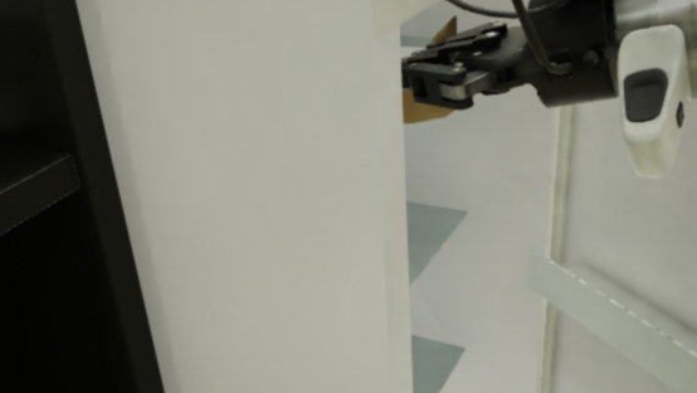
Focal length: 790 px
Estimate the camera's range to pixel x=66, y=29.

Roughly 50.0cm.

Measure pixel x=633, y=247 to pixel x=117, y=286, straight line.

Roughly 54.4cm.

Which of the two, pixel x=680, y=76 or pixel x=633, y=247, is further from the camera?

Pixel x=633, y=247.

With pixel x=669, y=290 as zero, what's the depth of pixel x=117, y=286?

Roughly -23.5cm.

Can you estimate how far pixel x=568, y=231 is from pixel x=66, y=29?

Roughly 63.4cm.

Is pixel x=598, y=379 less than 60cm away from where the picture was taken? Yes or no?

No.

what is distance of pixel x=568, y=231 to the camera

Roughly 93.4cm.

